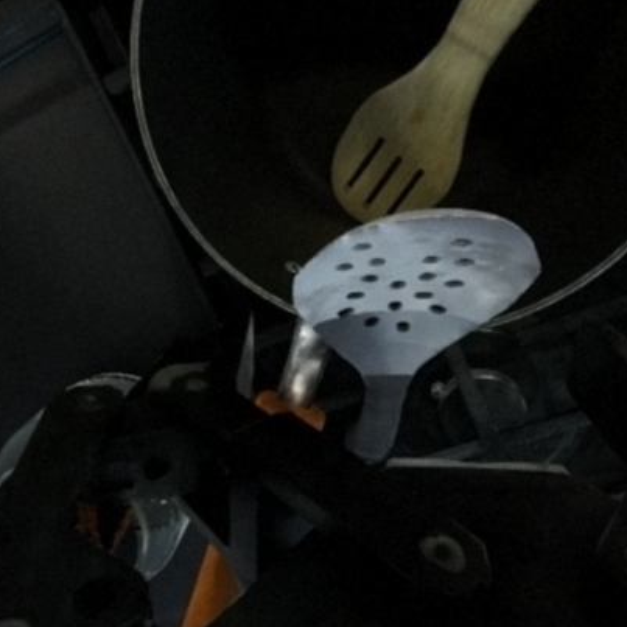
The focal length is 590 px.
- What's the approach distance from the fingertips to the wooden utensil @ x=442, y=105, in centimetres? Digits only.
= 11.6
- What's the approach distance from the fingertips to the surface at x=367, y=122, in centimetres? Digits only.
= 14.3
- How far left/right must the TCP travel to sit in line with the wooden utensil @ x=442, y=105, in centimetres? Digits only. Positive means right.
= 3.2
